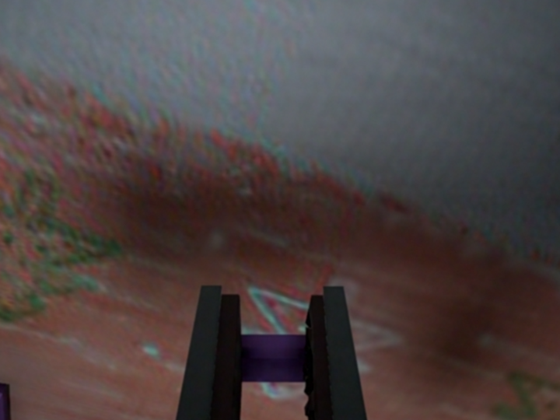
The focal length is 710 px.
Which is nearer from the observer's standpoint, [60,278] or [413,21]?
[413,21]

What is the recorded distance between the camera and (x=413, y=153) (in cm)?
14.1

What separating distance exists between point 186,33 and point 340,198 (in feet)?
0.153

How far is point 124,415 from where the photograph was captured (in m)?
0.189

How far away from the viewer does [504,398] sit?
0.186 metres

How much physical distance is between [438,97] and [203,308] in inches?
2.33

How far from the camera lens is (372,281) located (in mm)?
161

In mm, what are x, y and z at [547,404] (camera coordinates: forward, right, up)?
(187, 69, -50)

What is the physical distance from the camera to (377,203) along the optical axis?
14.8 cm

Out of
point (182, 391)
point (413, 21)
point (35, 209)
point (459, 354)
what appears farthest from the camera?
point (459, 354)

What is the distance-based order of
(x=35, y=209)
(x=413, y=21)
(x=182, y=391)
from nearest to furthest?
(x=182, y=391), (x=413, y=21), (x=35, y=209)

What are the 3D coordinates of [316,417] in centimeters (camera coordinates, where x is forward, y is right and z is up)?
(9.9, 0.5, -2.8)

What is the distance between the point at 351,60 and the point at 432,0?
0.057 feet

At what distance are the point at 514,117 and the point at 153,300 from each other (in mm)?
88

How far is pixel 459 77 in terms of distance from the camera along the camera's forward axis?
0.131 meters

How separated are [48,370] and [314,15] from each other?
0.367 ft

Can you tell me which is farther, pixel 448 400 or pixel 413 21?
pixel 448 400

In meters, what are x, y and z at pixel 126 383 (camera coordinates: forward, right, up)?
(0.182, -0.039, -0.044)

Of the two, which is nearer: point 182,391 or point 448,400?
point 182,391

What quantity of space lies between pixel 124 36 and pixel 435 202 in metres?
0.071

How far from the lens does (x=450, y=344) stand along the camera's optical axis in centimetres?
17.4

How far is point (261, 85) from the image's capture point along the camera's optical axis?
13.2 cm

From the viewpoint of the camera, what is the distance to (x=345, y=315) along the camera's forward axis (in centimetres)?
11.3
